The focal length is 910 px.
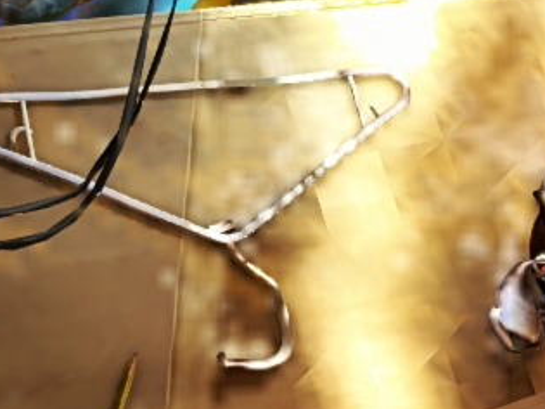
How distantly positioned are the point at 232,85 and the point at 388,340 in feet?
0.80

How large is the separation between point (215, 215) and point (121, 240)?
0.282 ft

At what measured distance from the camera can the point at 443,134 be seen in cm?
90.1

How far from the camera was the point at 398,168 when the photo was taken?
2.827ft

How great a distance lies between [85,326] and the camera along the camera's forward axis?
2.190 feet

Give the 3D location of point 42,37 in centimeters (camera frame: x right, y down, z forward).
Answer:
(-18.1, -13.2, 70.2)

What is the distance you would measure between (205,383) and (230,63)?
10.54 inches

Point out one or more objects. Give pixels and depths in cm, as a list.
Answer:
- clothes hanger (350, 146): 83.0 cm

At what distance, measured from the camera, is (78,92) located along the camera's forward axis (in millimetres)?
699

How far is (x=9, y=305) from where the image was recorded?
640 millimetres

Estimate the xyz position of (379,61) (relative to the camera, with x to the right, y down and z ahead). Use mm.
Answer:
(96, -135, 883)

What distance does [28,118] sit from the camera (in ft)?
2.23

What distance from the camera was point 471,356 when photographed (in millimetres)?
851

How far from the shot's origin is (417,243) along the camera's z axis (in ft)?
2.79
